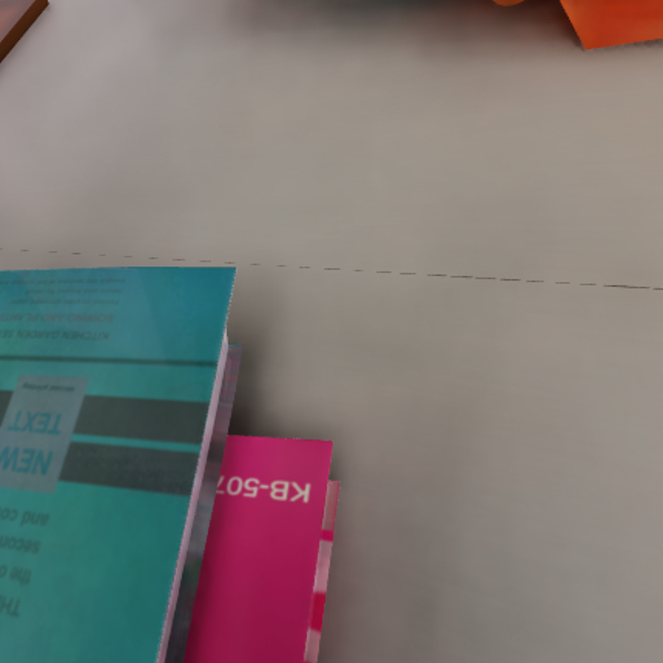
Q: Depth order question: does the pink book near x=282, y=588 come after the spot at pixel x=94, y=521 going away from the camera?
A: Yes
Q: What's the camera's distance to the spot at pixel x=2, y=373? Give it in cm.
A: 11.4 centimeters
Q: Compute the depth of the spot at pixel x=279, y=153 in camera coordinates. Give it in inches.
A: 10.5 inches
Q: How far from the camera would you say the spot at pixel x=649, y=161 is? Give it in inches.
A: 9.1 inches
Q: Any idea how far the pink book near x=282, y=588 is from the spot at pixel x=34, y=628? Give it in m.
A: 0.059 meters
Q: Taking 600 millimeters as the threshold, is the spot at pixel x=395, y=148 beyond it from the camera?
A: No
